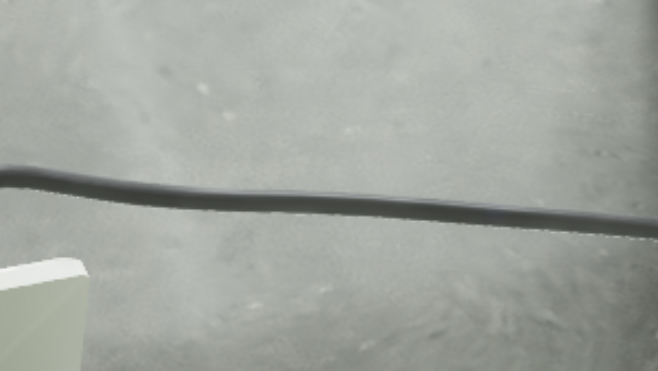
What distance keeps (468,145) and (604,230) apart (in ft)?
0.668

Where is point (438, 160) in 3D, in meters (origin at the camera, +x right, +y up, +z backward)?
(0.031, 0.007, -0.834)

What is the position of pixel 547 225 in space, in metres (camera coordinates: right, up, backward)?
(0.046, -0.009, -0.633)

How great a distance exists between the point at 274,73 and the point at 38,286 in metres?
0.354

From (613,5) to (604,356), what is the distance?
118mm

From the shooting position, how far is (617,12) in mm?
868

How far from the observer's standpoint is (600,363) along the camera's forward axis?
2.641 feet

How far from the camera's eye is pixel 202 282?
804 millimetres

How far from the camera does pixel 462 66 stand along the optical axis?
85.2 centimetres

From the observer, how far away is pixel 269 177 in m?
0.824

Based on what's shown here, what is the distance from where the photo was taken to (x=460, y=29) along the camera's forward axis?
0.859 meters

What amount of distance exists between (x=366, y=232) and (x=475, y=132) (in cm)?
4.7

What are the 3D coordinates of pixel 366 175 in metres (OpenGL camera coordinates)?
(0.010, 0.003, -0.828)

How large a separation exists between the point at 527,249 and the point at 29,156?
0.460ft

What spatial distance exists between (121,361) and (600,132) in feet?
0.514

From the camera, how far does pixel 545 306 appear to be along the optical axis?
0.812 m

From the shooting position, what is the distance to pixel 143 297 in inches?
31.47

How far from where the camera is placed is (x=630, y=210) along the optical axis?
832 millimetres
